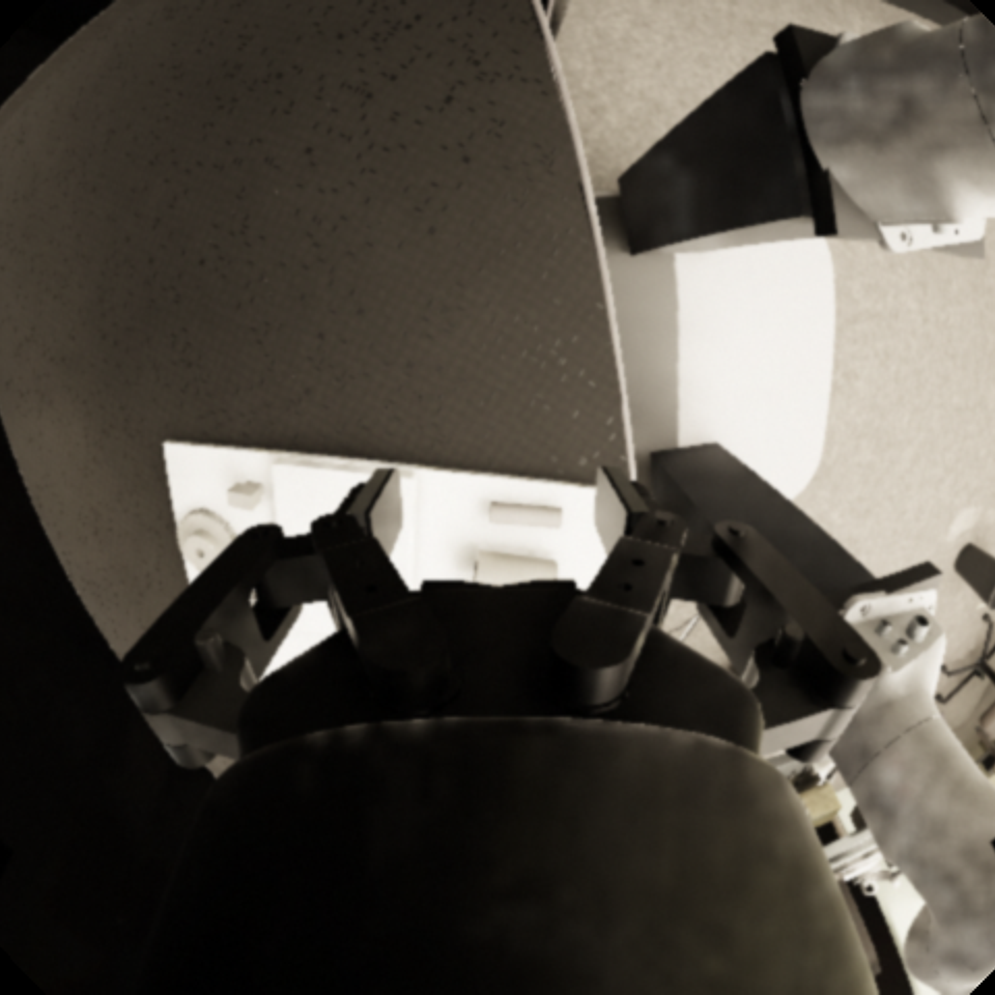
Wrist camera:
How far do I shift left or right to line up with the surface at (842, 131)?
[a] right 21.9 centimetres
[b] left 21.9 centimetres
[a] right 21.9 centimetres
What is the depth gap between the gripper fingertips and the thin grey rod seen at (498, 513), along the approach direction only?
[a] 23.5 centimetres
[b] 14.1 centimetres
[b] 14.1 centimetres
Check whether the end effector's approach axis comes within 5 centimetres of the surface at (401, 419).
[a] Yes
[b] No
[b] No
Along the approach direction, how far must the gripper still advance to reach the surface at (345, 336)?
[a] 32.6 centimetres
[b] 16.3 centimetres
[c] 65.0 centimetres
[d] 8.2 centimetres
[b] 16.3 centimetres
